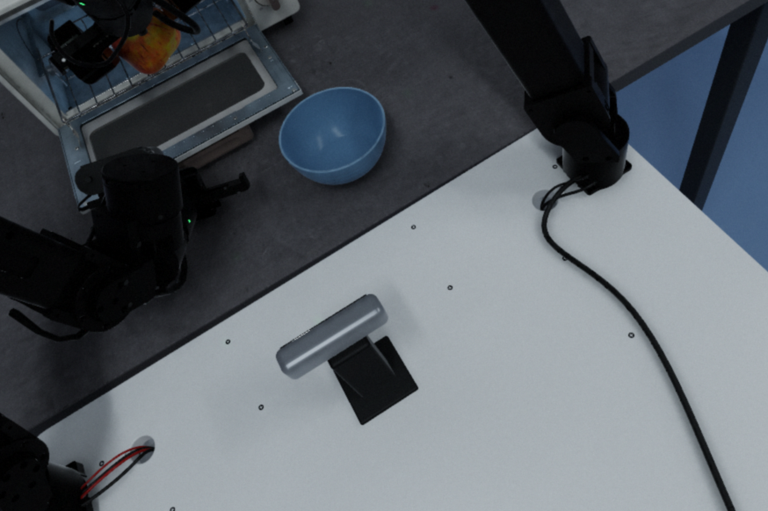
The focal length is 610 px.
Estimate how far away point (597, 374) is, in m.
0.523
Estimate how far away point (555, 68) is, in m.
0.491
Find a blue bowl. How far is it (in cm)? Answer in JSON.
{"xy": [345, 125], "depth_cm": 72.1}
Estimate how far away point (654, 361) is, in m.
0.519
